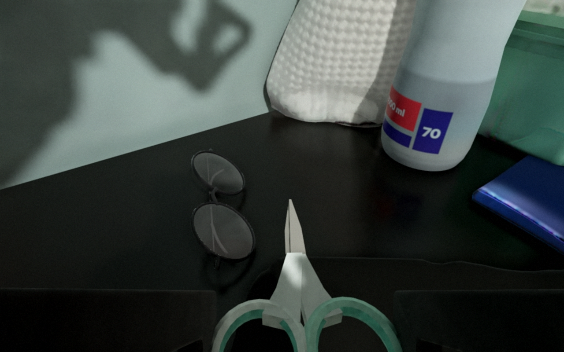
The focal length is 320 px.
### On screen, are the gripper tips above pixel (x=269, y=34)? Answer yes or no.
No.

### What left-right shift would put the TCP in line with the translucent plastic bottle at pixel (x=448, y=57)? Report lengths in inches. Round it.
Right by 5 inches.

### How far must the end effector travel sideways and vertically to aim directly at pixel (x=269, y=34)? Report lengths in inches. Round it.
Left by 1 inch, up by 7 inches.

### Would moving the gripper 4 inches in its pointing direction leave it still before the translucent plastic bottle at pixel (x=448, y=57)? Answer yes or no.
Yes.

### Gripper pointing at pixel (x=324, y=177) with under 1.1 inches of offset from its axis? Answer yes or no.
No.

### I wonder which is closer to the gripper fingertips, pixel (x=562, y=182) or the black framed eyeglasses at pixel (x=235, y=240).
The black framed eyeglasses at pixel (x=235, y=240).

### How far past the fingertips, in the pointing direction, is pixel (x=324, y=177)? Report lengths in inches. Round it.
9 inches.

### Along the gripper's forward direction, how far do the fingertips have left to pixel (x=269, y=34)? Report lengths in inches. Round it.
11 inches.

